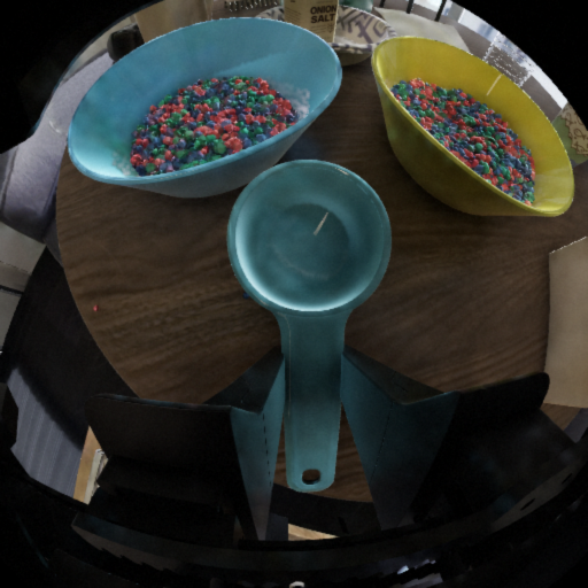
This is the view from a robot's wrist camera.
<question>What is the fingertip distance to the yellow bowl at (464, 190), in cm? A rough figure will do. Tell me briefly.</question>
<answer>The distance separating the yellow bowl at (464, 190) from the fingertips is 13 centimetres.</answer>
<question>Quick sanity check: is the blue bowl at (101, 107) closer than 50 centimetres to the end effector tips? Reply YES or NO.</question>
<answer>YES.</answer>
